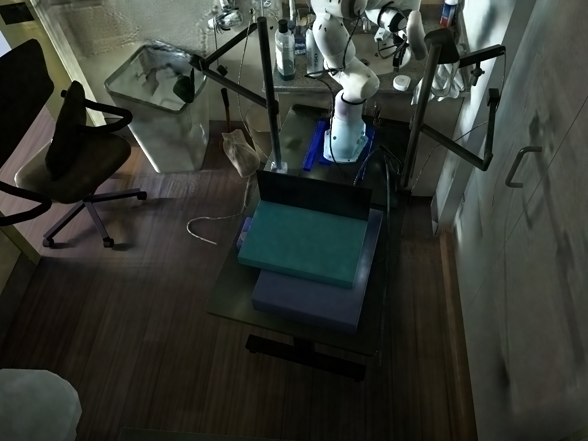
- From the camera, how far is the clear mouthwash bottle at (283, 46)?
- 7ft.
- From the camera, how far is the office chair at (78, 178)?
- 8ft.
- From the camera, how far is the large open bin at (161, 126)?
- 9ft.
- From the camera, how far is the teal rectangular block at (288, 216)?
- 6ft.
- From the camera, how far is the spot at pixel (215, 263)?
- 9ft.
- From the camera, how far is the tied bag at (236, 155)?
- 10ft.
- Could you estimate how far the spot at pixel (368, 271) is from the camera?
- 5ft.
- Estimate the distance that separates the spot at pixel (274, 397) and the large open bin at (161, 126).
- 5ft.
